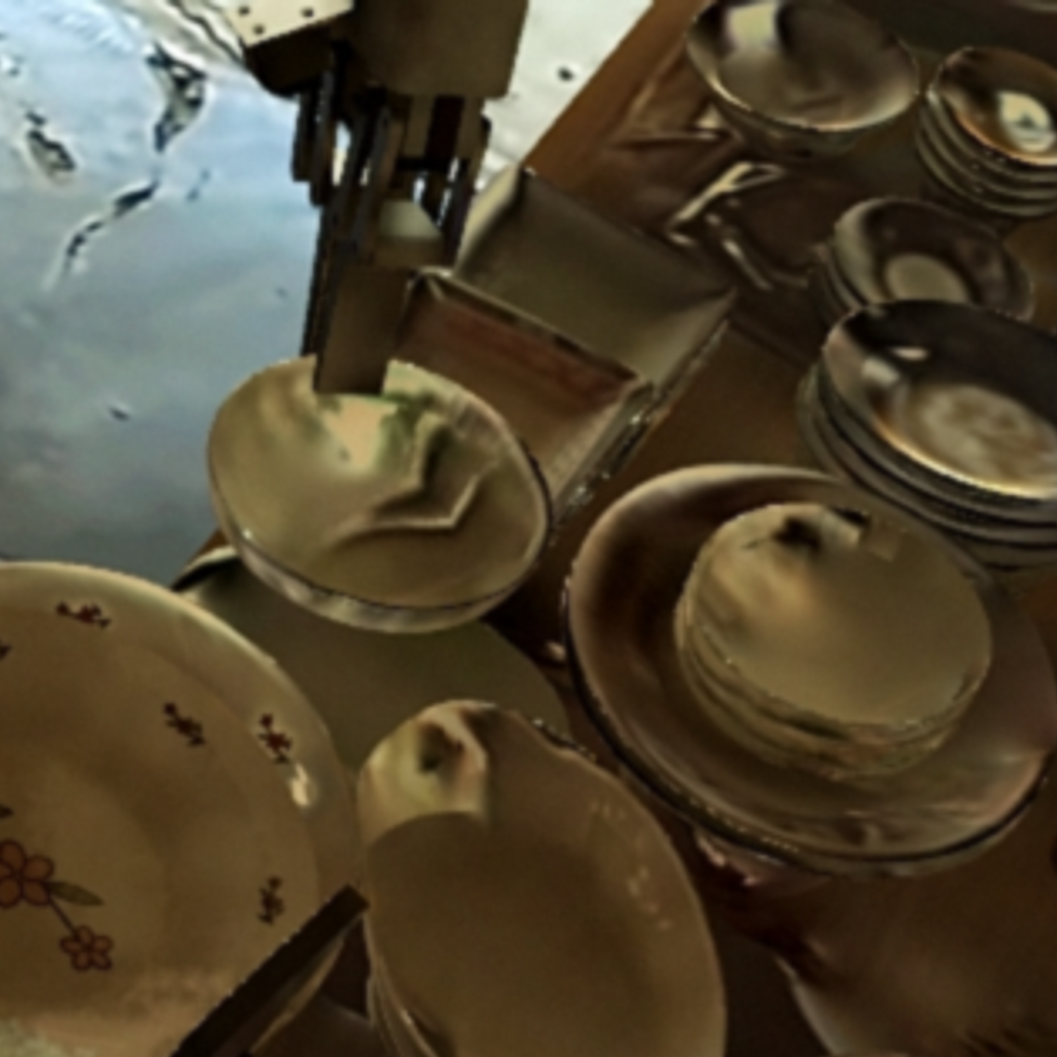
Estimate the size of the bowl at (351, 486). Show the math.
Physical size ≈ 11.3 cm
Opposite edges: (215, 413), (531, 571)
Size in the image = √((531 − 215)² + (571 − 413)²) = 353 px
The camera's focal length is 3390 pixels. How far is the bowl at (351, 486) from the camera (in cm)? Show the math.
Distance from the camera = focal length × physical size / size in the image = 3390 × 11.3 / 353 = 108.5 cm
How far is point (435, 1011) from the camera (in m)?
1.130
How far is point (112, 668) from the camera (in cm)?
113.6
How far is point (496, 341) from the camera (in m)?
1.353
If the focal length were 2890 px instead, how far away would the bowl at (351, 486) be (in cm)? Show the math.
Distance from the camera = focal length × physical size / size in the image = 2890 × 11.3 / 353 = 92.5 cm
